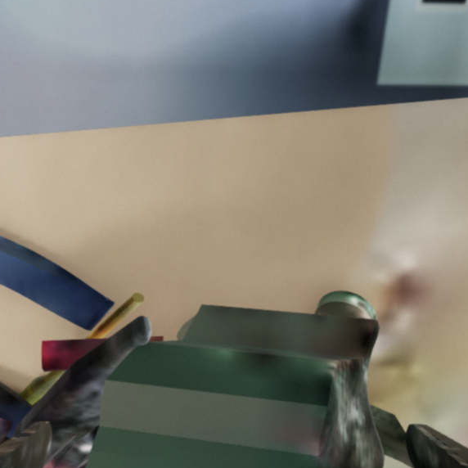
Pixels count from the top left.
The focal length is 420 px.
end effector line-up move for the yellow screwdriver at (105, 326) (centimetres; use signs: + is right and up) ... (-4.0, +0.5)
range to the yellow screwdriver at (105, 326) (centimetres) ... 13.9
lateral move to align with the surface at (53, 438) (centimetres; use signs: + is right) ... -5.1
